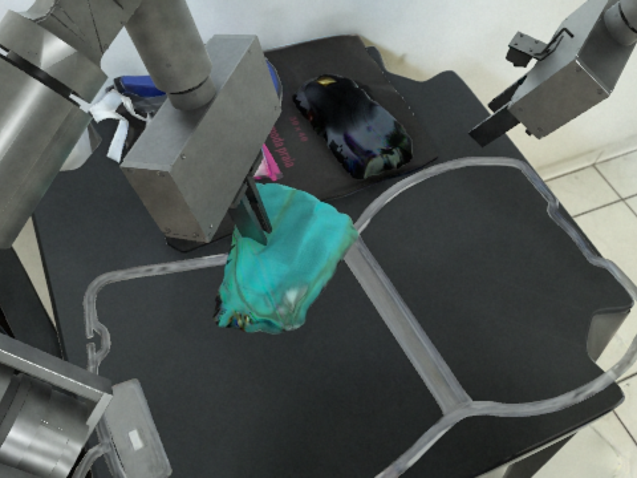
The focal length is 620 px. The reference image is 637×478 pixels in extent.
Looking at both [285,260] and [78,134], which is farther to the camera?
[285,260]

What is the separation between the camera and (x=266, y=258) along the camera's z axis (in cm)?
61.0

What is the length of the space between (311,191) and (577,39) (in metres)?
0.414

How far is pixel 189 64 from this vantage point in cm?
45.1

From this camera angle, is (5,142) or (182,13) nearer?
(5,142)

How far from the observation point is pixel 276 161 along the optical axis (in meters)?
0.880

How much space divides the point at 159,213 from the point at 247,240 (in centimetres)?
13.7

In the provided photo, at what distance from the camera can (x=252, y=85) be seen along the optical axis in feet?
1.757

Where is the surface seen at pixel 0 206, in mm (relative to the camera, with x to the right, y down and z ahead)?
(-171, -18, 340)

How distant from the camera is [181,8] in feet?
1.407

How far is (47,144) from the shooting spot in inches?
13.60

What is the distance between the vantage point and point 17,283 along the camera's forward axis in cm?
80.1

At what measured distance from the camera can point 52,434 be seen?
37.3cm

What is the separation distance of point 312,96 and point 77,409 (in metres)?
0.635

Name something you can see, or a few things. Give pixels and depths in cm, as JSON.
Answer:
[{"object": "glossy black garment", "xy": [353, 117], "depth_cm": 90.6}, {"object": "turquoise folded garment", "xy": [303, 235], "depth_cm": 63.0}, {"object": "white label strip", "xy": [114, 152], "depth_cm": 87.0}]

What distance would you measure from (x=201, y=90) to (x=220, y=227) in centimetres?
35.1

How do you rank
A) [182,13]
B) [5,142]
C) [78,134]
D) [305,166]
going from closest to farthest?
1. [5,142]
2. [78,134]
3. [182,13]
4. [305,166]

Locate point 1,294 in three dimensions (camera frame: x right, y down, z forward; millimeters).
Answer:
(-396, 69, 790)
